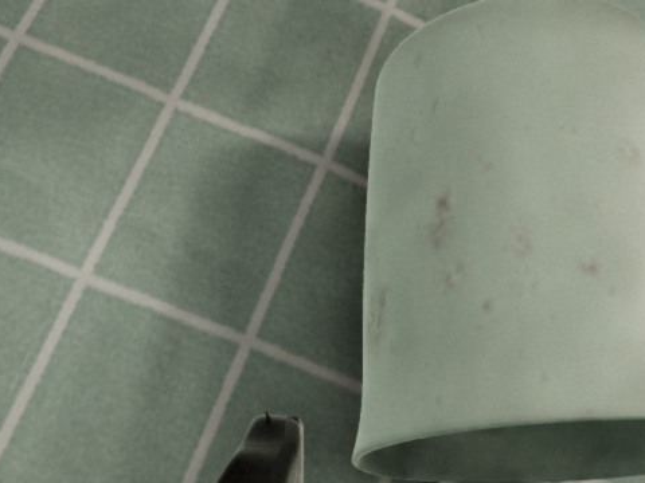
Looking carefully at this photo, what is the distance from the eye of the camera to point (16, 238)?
0.189 metres

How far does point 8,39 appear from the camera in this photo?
20.3cm

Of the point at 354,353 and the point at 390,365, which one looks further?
the point at 354,353

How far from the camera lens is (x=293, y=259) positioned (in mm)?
196

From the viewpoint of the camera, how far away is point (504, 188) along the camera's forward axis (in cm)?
14.1

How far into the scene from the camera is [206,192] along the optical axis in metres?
0.199

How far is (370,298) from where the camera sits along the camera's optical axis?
6.25 inches

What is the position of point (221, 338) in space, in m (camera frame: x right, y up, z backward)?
(-0.022, -0.021, -0.189)

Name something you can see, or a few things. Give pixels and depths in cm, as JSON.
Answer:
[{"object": "light green cup", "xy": [509, 341], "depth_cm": 13.1}]

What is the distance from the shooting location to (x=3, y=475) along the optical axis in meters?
0.176

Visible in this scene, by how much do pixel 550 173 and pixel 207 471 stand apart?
9.4cm

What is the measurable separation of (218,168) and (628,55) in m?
0.093

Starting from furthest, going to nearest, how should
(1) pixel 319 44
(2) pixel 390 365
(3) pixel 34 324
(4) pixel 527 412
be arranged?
(1) pixel 319 44 > (3) pixel 34 324 > (2) pixel 390 365 > (4) pixel 527 412

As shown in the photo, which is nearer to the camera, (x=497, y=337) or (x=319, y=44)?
(x=497, y=337)

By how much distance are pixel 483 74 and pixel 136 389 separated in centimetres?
9.7

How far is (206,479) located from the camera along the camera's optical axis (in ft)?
0.589

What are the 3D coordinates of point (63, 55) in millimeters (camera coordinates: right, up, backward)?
(-61, 44, -203)

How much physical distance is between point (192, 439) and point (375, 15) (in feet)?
0.375
